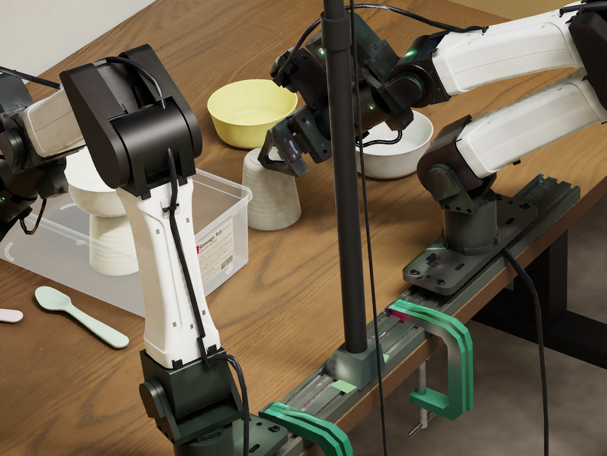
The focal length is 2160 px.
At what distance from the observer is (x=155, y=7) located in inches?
125.36

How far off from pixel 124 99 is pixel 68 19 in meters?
0.987

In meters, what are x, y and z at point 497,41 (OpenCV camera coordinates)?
(0.211, -0.204, 2.362)

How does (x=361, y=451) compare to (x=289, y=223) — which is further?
(x=361, y=451)

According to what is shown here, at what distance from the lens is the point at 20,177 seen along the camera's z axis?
2.327 metres

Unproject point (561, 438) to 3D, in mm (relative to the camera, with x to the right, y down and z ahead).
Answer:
(413, 337, 3464)

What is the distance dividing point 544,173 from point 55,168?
70.6 centimetres

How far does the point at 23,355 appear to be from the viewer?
97.91 inches

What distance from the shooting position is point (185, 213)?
2083 millimetres

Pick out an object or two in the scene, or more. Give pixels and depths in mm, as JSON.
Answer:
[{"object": "mint green spoon", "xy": [45, 299], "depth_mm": 2567}]

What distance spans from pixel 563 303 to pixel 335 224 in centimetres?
107.6

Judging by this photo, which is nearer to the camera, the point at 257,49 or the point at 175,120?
the point at 175,120

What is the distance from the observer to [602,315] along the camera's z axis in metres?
3.734

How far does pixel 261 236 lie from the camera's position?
266.3 cm

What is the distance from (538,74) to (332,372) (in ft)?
2.415

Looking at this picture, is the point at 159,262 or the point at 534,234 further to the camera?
the point at 534,234

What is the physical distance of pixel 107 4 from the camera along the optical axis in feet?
10.209

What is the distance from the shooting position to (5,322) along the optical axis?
2543mm
